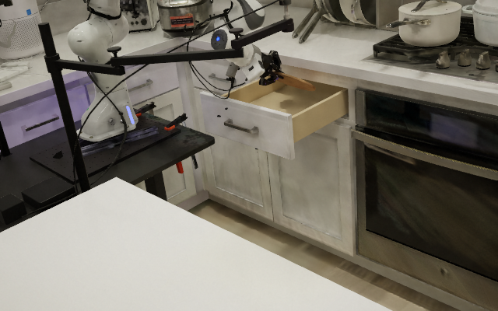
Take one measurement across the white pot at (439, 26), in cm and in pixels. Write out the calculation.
Real size: about 19.5 cm
Edges: (399, 30), (459, 26)
Size in pixels = sqrt((459 - 399)^2 + (30 - 26)^2) = 60 px
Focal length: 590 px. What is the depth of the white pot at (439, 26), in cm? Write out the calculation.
Distance from the camera = focal length * real size / size in pixels = 590 * 19.5 / 60 = 191.8 cm
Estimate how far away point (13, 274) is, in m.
1.129
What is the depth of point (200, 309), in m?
0.986
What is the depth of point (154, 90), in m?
2.654
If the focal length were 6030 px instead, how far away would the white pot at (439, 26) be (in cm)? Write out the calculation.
Distance from the camera = focal length * real size / size in pixels = 6030 * 19.5 / 60 = 1959.8 cm
